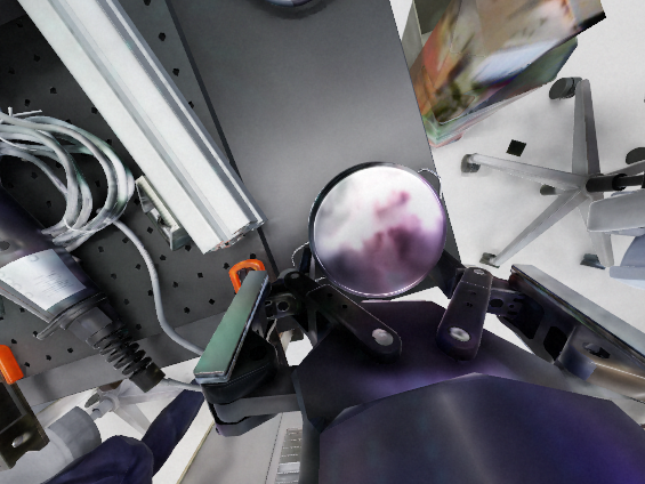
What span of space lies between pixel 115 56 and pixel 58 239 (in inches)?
5.51

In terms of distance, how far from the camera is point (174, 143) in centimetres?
13.4

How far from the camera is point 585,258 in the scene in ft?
2.71

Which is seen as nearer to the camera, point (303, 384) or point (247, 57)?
point (303, 384)

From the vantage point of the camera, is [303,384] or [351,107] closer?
[303,384]

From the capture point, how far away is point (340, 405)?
5.6cm

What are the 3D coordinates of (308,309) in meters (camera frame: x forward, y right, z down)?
(0.097, -0.006, 0.032)

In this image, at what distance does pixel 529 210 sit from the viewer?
0.83 metres

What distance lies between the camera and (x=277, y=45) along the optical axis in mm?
171

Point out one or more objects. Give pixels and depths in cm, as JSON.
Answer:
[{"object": "metal pot", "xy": [386, 231], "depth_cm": 12.8}, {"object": "black cylinder", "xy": [21, 274], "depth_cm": 14.9}]

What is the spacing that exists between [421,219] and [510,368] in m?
0.08

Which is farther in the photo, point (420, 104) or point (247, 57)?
point (420, 104)

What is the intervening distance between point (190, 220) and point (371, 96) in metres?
0.16

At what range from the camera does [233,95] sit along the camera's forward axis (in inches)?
6.98

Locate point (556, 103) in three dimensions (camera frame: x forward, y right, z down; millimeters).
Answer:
(785, 843, -497)

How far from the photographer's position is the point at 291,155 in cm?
18.1

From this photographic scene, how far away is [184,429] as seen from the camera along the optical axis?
75.9 cm

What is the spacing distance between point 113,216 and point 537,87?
0.90m
